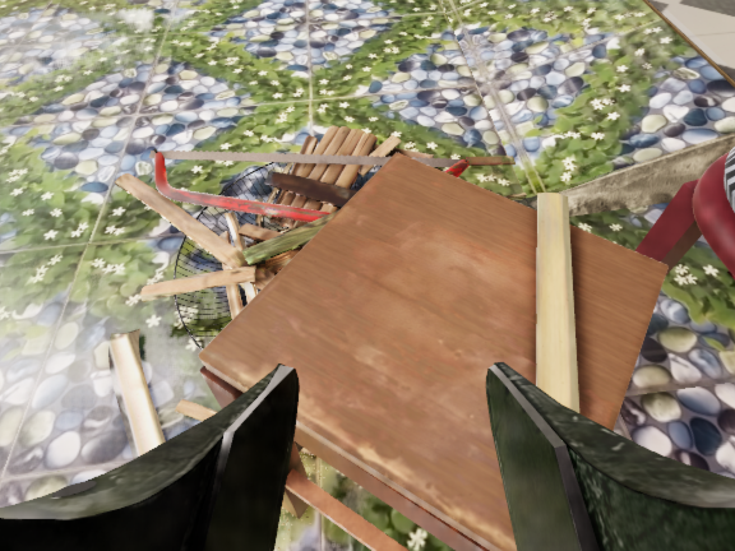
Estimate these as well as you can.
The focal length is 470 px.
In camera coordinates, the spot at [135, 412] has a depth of 65.3cm.
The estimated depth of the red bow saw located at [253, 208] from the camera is 80.4cm.
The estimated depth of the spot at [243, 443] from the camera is 9.7cm.
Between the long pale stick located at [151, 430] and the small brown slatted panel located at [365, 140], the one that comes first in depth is the long pale stick.
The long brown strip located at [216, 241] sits 76.1cm from the camera.
